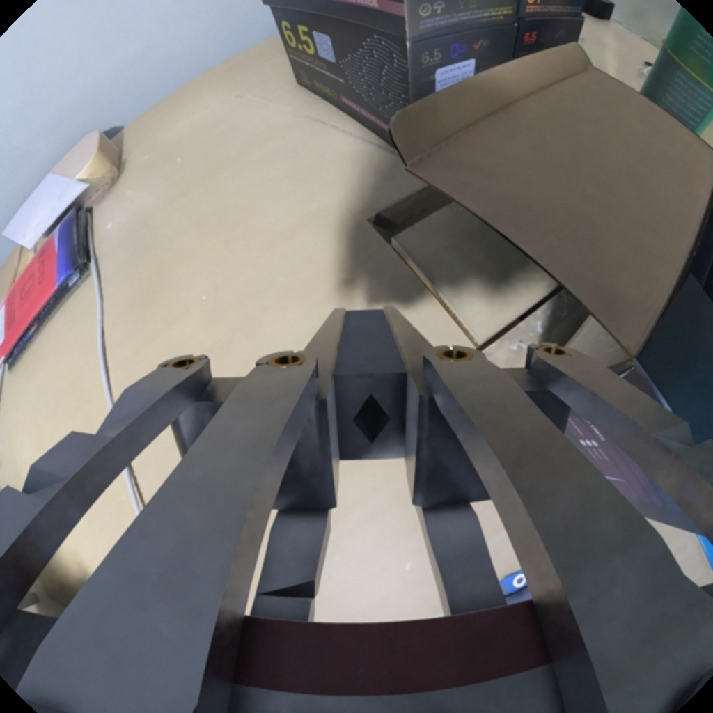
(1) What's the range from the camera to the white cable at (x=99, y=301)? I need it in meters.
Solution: The z-distance from the camera to the white cable at (x=99, y=301) is 0.213 meters.
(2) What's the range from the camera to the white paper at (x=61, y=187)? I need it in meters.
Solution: The z-distance from the camera to the white paper at (x=61, y=187) is 0.212 meters.
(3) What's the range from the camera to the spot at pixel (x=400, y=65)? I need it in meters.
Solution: The z-distance from the camera to the spot at pixel (x=400, y=65) is 0.128 meters.
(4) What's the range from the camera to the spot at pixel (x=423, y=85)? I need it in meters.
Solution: The z-distance from the camera to the spot at pixel (x=423, y=85) is 0.142 meters.
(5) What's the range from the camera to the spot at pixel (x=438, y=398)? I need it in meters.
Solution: The z-distance from the camera to the spot at pixel (x=438, y=398) is 0.042 meters.
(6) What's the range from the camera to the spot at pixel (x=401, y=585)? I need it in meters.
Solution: The z-distance from the camera to the spot at pixel (x=401, y=585) is 0.147 meters.
